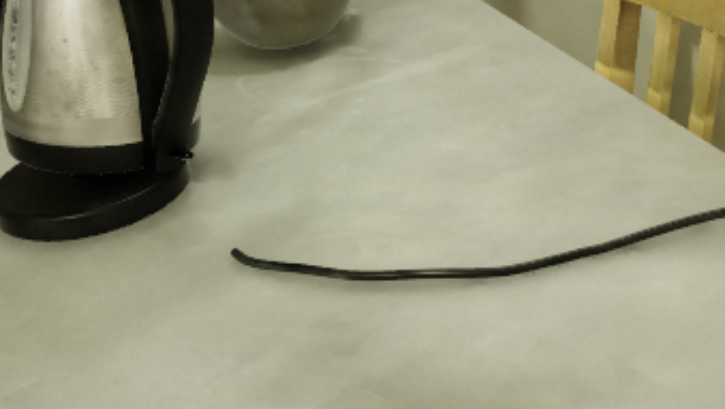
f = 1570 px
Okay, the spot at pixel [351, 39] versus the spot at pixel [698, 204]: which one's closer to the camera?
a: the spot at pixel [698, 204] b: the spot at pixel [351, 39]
a: the spot at pixel [698, 204]
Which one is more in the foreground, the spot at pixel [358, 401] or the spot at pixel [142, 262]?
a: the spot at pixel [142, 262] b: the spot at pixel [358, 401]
b: the spot at pixel [358, 401]
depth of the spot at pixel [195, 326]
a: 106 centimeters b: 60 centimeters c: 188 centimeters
a: 106 centimeters
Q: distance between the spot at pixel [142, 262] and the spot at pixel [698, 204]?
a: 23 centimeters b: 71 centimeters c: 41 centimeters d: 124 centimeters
c: 41 centimeters
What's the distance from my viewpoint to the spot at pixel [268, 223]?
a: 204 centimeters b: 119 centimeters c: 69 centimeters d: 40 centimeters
b: 119 centimeters
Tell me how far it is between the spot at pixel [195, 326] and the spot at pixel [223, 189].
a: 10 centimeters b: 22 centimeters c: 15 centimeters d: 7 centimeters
b: 22 centimeters
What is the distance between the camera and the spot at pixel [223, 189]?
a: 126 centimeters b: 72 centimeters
a: 126 centimeters
